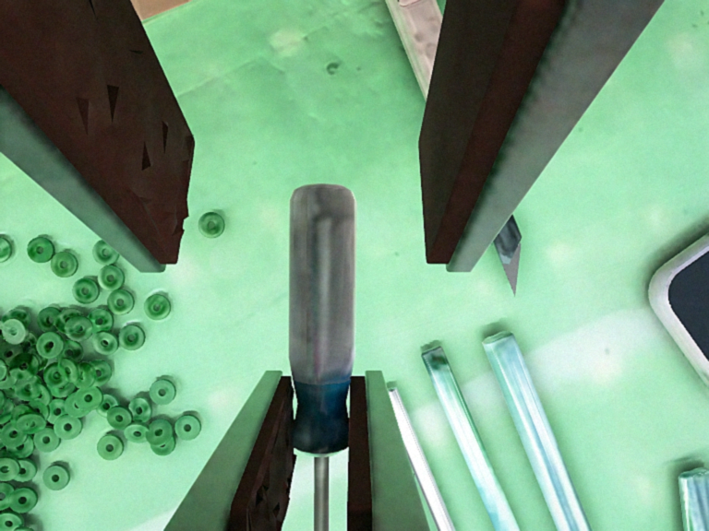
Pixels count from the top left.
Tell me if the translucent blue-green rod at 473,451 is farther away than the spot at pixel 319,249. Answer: Yes
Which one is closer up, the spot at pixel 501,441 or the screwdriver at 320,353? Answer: screwdriver at 320,353
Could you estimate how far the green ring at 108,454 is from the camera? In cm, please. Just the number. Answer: 19.4
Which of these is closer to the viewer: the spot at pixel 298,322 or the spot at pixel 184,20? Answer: spot at pixel 298,322
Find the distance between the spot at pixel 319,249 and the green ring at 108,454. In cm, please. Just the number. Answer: 15.8
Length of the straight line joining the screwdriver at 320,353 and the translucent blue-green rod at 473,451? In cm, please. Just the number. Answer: 12.7
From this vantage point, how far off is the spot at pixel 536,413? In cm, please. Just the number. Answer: 18.5
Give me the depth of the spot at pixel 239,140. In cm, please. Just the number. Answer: 19.4
